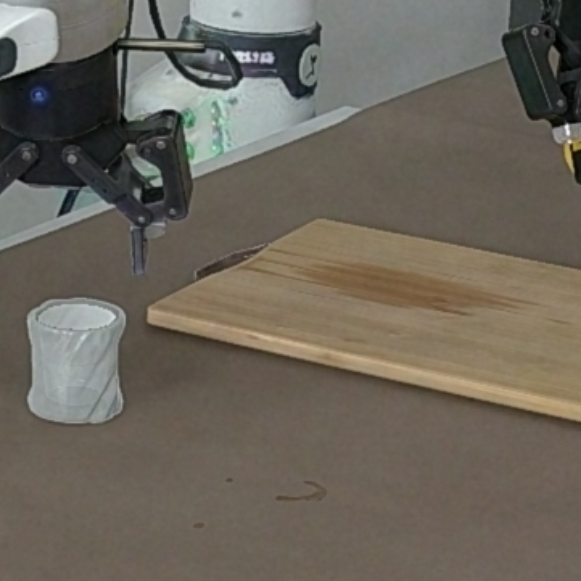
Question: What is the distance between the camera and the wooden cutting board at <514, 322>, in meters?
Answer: It's about 1.81m away.

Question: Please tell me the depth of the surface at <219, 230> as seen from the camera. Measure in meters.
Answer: Estimated at 2.02m.

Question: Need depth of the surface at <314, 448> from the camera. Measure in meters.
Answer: That's 1.63m.

